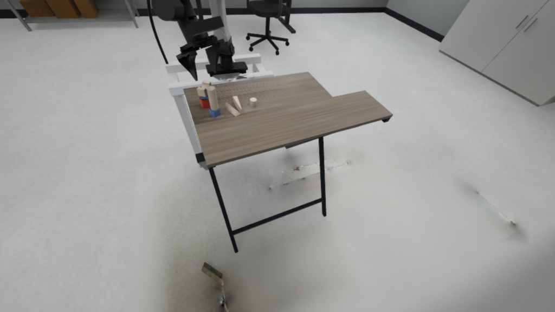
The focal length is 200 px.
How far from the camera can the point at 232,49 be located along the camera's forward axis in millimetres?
909

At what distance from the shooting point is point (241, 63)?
1.021 m

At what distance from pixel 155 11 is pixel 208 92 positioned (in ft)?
0.836

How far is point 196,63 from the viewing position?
103.7 centimetres

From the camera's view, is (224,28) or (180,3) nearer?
(180,3)

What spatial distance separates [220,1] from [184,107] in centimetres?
52.6

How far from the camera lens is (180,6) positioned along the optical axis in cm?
49.4

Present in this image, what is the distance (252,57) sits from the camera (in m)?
1.128

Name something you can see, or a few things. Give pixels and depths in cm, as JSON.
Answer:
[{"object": "tall wooden cylinder", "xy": [215, 107], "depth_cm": 74.6}]

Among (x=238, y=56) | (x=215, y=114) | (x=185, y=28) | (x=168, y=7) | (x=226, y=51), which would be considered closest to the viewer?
(x=168, y=7)

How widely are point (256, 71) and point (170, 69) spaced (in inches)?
17.91

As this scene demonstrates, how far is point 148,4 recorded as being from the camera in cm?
80.4

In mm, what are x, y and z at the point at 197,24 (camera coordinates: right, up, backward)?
(-202, 331, -494)

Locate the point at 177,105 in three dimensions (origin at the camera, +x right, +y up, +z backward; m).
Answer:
(-0.519, 0.263, -1.022)

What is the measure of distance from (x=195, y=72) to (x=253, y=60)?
0.612 meters

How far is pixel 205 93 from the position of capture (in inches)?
28.90

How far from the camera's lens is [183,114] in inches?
42.34

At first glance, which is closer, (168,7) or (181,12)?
(168,7)
